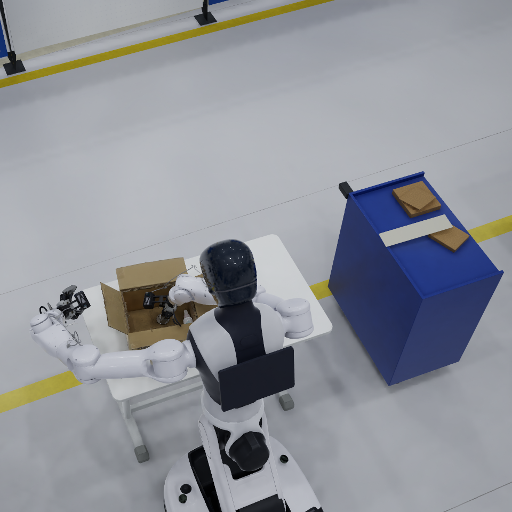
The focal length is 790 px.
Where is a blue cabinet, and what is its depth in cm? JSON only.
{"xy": [390, 276], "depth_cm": 358.3}
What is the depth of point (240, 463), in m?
2.89
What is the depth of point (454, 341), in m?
3.81
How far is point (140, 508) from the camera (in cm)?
367.3
